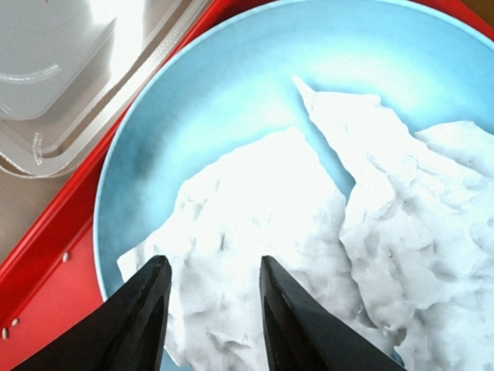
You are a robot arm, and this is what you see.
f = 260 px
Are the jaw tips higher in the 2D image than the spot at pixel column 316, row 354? Yes
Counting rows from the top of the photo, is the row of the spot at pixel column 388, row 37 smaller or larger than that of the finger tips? Smaller
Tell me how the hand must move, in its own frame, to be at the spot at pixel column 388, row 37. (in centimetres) Right: 7.1 centimetres / up: 7.5 centimetres / forward: 5.4 centimetres
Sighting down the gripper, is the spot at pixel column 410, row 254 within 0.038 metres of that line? No
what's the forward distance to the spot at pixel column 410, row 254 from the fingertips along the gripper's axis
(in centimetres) About 1.0 centimetres
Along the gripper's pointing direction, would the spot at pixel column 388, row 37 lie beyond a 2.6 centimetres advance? Yes
